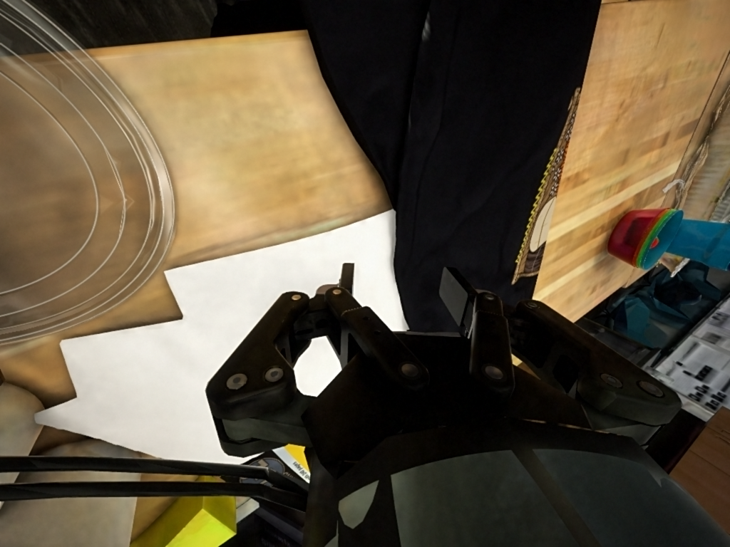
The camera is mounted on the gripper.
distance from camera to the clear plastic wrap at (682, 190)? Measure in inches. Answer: 23.8
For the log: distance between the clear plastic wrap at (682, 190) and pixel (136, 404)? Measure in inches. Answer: 42.2
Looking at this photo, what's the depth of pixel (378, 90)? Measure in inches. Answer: 7.3
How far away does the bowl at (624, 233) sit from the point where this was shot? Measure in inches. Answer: 19.5
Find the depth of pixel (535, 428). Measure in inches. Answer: 1.5
